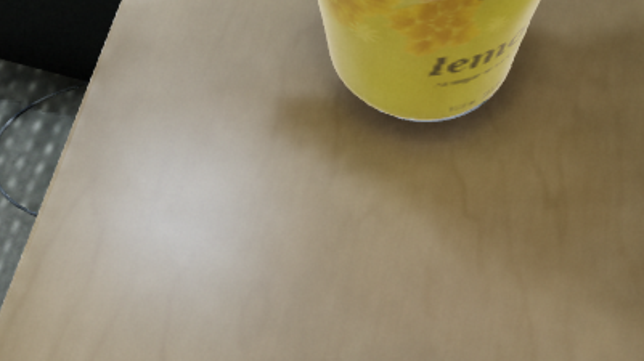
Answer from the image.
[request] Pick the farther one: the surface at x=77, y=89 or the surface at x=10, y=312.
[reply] Measured from the camera, the farther of the surface at x=77, y=89 and the surface at x=10, y=312 is the surface at x=77, y=89.
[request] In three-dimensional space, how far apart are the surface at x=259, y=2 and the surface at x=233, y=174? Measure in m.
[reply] Taking depth into account, the surface at x=259, y=2 and the surface at x=233, y=174 are 0.073 m apart.
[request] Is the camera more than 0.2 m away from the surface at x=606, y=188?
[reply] Yes.
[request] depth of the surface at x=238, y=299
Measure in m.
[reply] From where the picture was taken, the surface at x=238, y=299 is about 0.302 m away.
